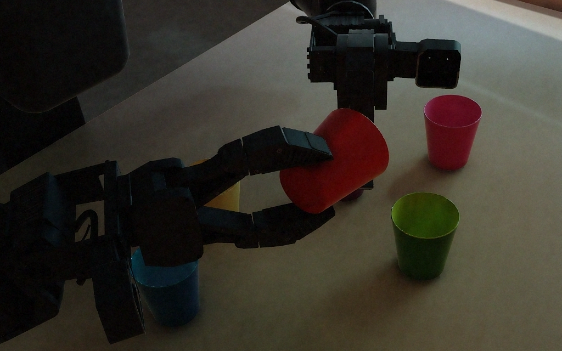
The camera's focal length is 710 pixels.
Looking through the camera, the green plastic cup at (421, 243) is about 78.4 centimetres away.
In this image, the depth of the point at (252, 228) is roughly 65.7 centimetres.
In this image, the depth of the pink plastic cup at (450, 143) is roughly 94.7 centimetres.
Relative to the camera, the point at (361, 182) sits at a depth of 65.6 centimetres.
